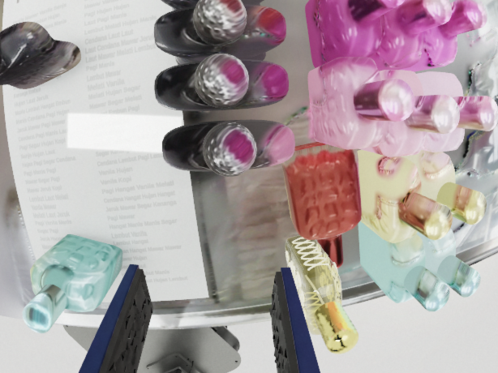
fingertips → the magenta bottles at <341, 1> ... 17.3 centimeters
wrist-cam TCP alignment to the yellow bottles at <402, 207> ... right 11.6 centimeters / up 0.3 centimeters
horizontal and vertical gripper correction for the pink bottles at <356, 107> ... right 7.9 centimeters / up 6.2 centimeters
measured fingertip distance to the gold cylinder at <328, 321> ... 9.6 centimeters
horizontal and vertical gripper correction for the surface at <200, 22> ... left 0.5 centimeters / up 10.4 centimeters
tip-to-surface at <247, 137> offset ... right 1.6 centimeters / up 5.1 centimeters / forward 4.4 centimeters
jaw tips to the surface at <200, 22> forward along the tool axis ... 5.5 centimeters
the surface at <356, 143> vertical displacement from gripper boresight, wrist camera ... up 3.9 centimeters
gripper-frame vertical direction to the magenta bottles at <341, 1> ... up
